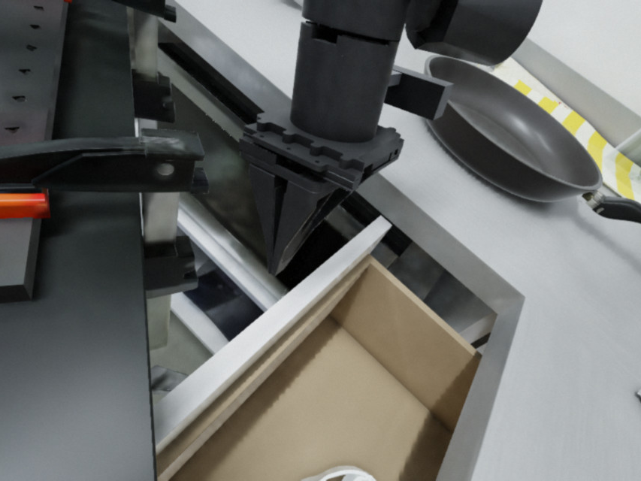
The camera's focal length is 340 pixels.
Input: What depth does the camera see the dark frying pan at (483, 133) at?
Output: About 391 millimeters.
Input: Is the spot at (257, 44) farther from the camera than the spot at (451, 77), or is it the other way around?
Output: The spot at (451, 77).
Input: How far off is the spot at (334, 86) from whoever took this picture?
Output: About 184 millimeters.
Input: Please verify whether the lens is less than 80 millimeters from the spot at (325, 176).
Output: Nope.
